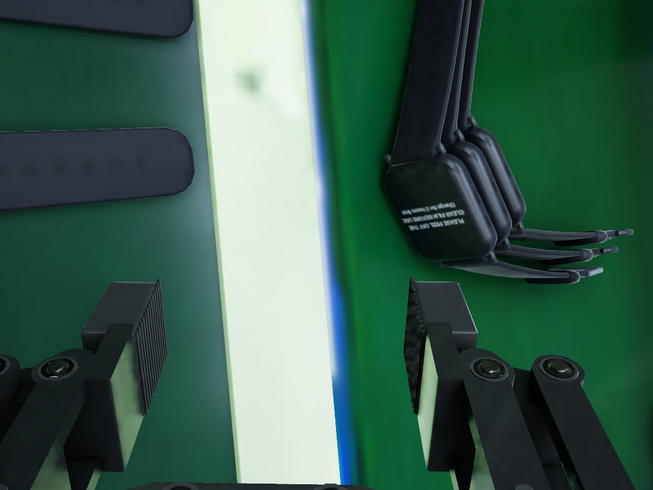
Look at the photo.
the black smartwatch at pixel x=443, y=226 depth: 10.0 inches
camera depth of the surface at x=579, y=442: 3.5 inches
depth of the surface at x=322, y=191: 10.0 inches
depth reading for the surface at x=106, y=281: 8.1 inches
range to the surface at x=569, y=465: 3.4 inches
closest to lens, the surface at x=502, y=92 or the surface at x=199, y=422: the surface at x=199, y=422
lens-to-surface at x=338, y=348 distance: 10.1 inches
